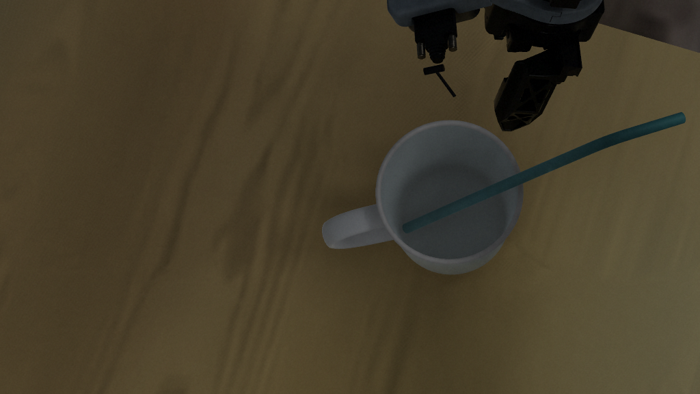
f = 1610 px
what is distance between the teal bent straw at x=551, y=165 and point x=597, y=141
Report lengths in inches.
Roughly 1.5 inches.
what is distance between point x=568, y=36 and point x=472, y=139
Report lengths in inches.
Roughly 8.1 inches.
what is distance between point x=496, y=226 and point x=487, y=218
Report lengths in inches.
Roughly 0.3 inches.
what is distance between point x=491, y=195 and point x=404, y=204
Report lengths in inches.
Roughly 3.8 inches.
What is the distance between the camera and point x=487, y=218, in inches?
Approximately 44.8 inches.
Can you tell me which is farther away, point x=568, y=36 or the teal bent straw at x=551, y=165?
The more distant is the teal bent straw at x=551, y=165.
